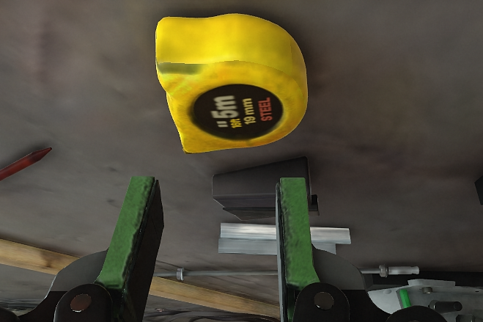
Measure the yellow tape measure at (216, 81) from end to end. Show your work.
Physical size ≈ 6.3 cm
Edge pixels: (162, 86), (306, 74)
Apparent size = sqrt((306 - 162)^2 + (86 - 74)^2) = 144 px
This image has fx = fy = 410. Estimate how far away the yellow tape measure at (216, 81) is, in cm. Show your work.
Depth = focal length * physical size / apparent size = 410 * 6.3 / 144 = 17.9 cm
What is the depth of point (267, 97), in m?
0.179
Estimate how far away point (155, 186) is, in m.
0.121
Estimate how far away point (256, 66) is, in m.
0.164
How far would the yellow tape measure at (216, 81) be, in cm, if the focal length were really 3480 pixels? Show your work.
Depth = focal length * physical size / apparent size = 3480 * 6.3 / 144 = 152.2 cm
